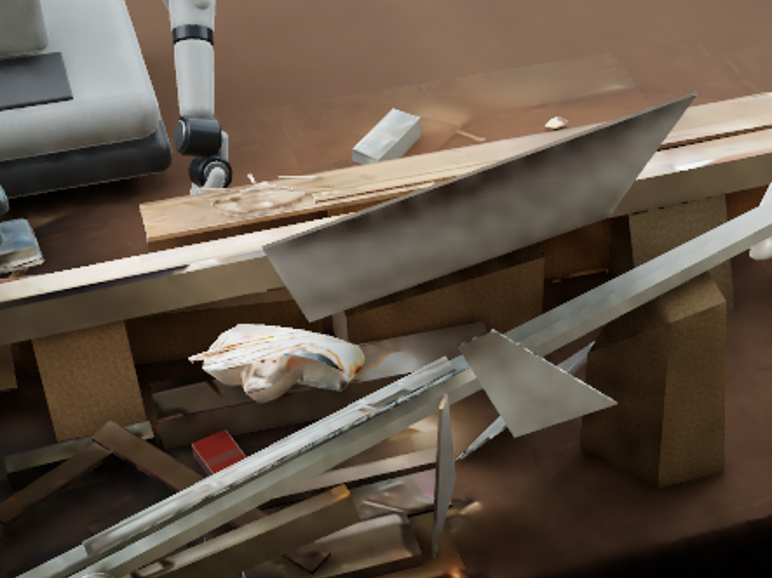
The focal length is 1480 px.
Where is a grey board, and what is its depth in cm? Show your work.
Pixel: (340, 262)
Edges: (286, 284), (654, 153)
Size in pixels = √((654 − 286)² + (284 − 153)²) = 391 px
Real size ≈ 49.4 cm
Distance = focal length × real size / size in pixels = 1480 × 49.4 / 391 = 187.0 cm
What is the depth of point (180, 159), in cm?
272.7
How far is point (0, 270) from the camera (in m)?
2.488
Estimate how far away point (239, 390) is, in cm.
223.6
